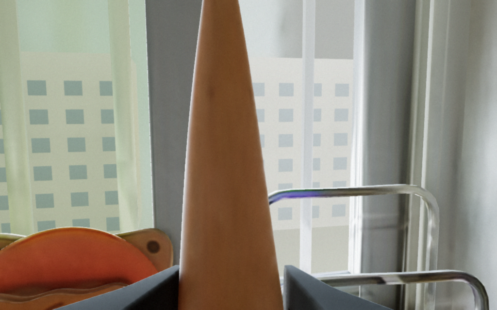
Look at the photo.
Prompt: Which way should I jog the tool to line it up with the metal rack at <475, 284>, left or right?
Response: Looks like right.

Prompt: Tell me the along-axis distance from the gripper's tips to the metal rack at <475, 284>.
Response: Around 211 millimeters to go.

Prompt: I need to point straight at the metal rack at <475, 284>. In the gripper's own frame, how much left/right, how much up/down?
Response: The gripper should go 217 millimeters to the right and 134 millimeters down.

